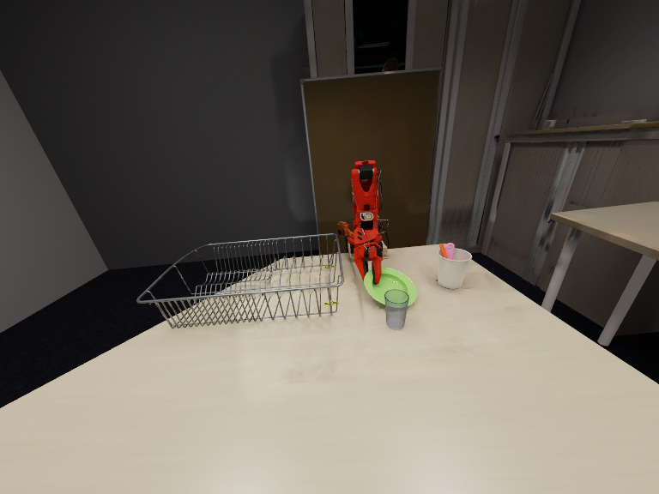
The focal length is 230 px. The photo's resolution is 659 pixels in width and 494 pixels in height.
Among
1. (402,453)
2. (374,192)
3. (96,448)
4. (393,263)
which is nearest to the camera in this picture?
(402,453)

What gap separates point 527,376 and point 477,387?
0.08 meters

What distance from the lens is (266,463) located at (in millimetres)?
270

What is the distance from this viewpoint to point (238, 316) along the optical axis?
52.1cm

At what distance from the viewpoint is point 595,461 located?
249mm

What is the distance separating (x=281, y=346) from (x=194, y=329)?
21.3 centimetres

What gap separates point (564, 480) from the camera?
0.24 metres

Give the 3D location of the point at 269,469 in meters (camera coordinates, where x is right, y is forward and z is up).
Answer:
(-0.071, 0.265, -0.262)

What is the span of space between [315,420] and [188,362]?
10.39 inches

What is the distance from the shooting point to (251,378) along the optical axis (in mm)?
374

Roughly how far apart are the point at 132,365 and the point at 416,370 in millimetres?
509

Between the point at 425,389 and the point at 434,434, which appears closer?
the point at 434,434

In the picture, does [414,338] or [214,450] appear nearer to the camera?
[214,450]

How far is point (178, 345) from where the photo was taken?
1.493ft

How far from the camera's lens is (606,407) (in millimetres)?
296

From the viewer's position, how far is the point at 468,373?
353 mm

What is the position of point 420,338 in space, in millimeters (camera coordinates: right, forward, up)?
(172, 423, -172)
